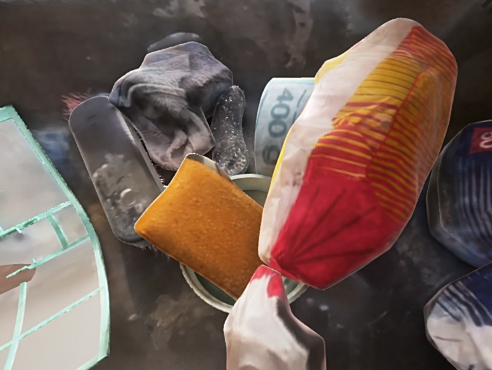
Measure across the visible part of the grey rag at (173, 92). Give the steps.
True size ~ 12.1 cm
Opposite edges: (146, 55), (214, 146)
Size in pixels = sqrt((214 - 146)**2 + (146 - 55)**2) = 114 px
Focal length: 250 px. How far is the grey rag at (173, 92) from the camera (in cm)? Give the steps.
Distance from the camera = focal length * true size / size in pixels = 250 * 12.1 / 114 = 26.5 cm
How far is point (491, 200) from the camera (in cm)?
24.3
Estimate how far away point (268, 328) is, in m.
0.125
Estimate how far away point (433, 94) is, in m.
0.197
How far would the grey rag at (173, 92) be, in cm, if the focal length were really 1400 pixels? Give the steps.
Distance from the camera = focal length * true size / size in pixels = 1400 * 12.1 / 114 = 148.6 cm
